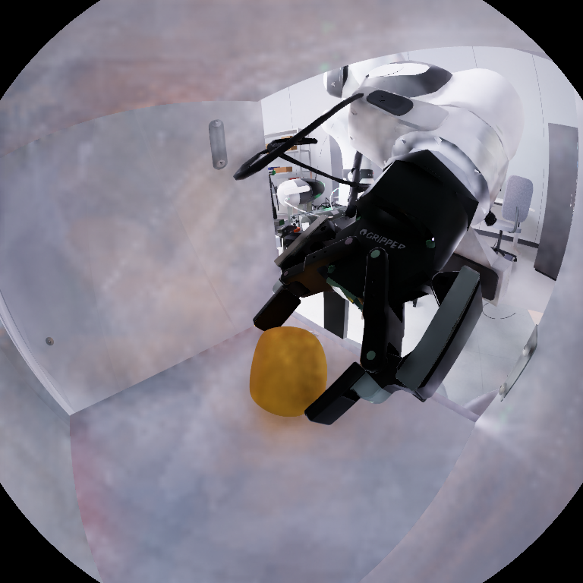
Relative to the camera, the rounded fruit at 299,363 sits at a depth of 0.136 m.
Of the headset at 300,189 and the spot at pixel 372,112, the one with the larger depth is the headset at 300,189.
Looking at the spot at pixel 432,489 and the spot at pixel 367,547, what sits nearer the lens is the spot at pixel 367,547.
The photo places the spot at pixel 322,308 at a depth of 1.727 m.
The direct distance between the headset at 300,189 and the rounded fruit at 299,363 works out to 0.736 m.
